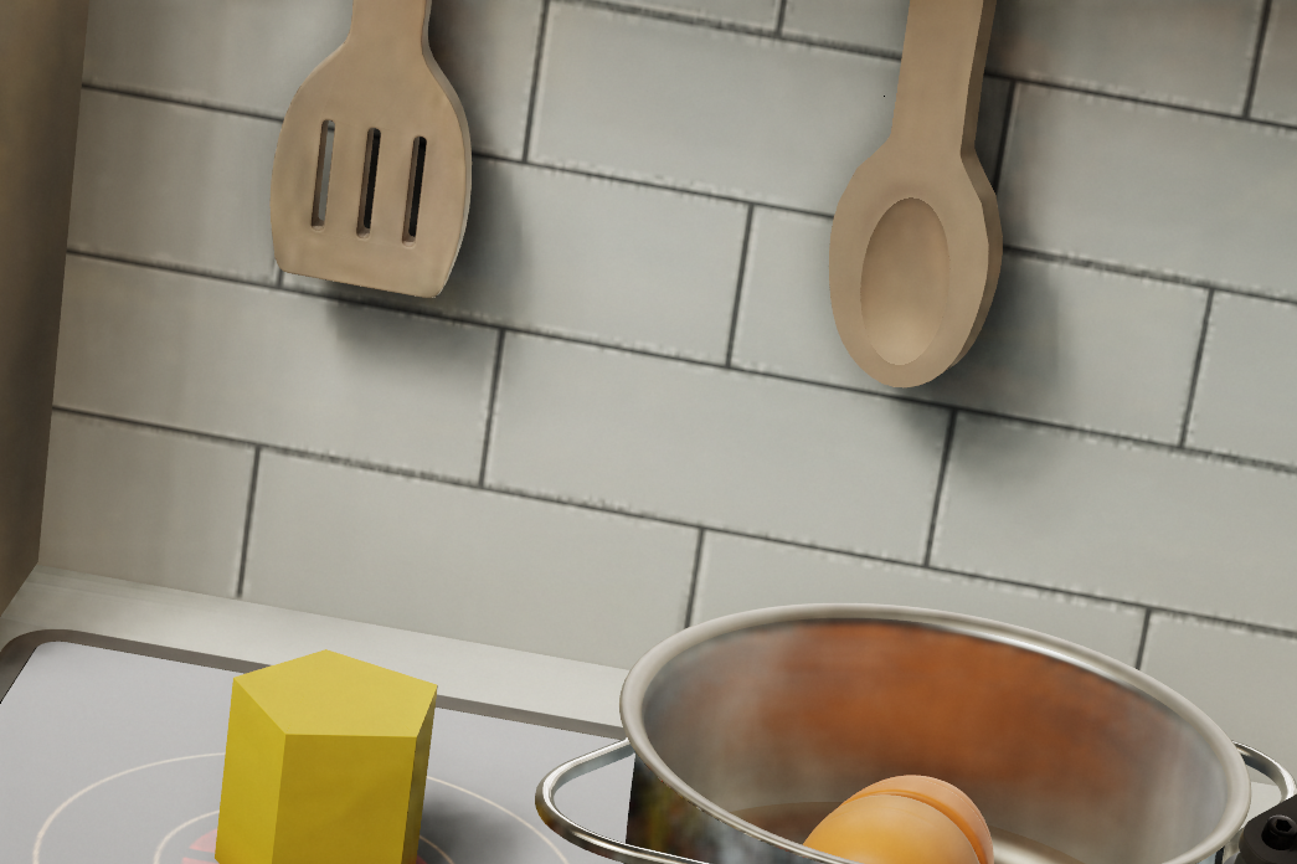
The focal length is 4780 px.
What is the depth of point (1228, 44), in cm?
98.5
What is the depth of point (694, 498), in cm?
103.9
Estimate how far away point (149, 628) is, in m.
1.041
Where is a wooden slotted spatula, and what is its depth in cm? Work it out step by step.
Position in the image: (368, 97)
Edge pixels: (281, 124), (471, 156)
Apparent size = sqrt((471 - 281)^2 + (156 - 124)^2) = 193 px
Actual size: about 4.0 cm
Depth = focal length * actual size / apparent size = 4780 * 4.0 / 193 = 99.1 cm
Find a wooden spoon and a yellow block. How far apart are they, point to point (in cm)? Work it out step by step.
Wooden spoon: pixel (921, 287), depth: about 99.3 cm
Yellow block: pixel (313, 765), depth: about 90.9 cm
Offset across the image: about 15.2 cm
Depth offset = 99.3 - 90.9 = 8.4 cm
Total distance = sqrt(offset across the image^2 + depth offset^2) = sqrt(15.2^2 + 8.4^2) = 17.4 cm
